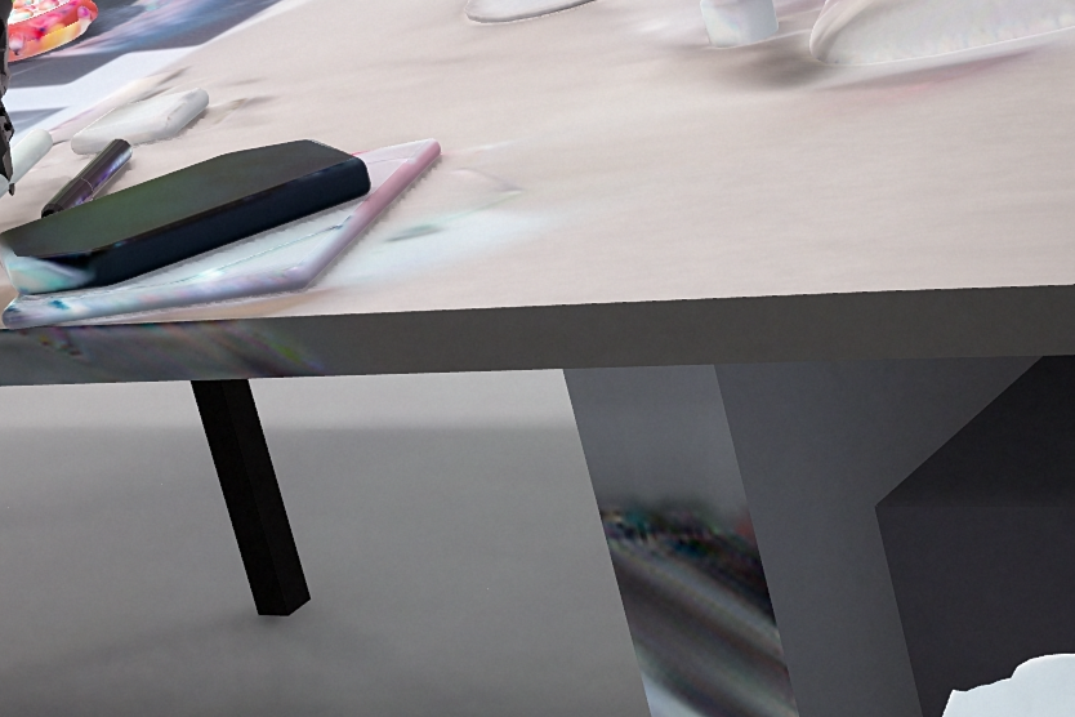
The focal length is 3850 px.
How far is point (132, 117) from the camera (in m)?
2.303
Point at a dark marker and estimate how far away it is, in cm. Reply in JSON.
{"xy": [115, 157], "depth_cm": 223.2}
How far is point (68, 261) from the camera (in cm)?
197.2
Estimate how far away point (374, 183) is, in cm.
203.1
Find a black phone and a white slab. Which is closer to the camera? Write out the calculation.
Black phone: pixel (277, 179), depth ≈ 200.2 cm
White slab: pixel (137, 123), depth ≈ 229.1 cm
Comparison: 200.2 < 229.1
Closer to the camera: black phone
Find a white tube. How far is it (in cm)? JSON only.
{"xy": [29, 155], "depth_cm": 222.5}
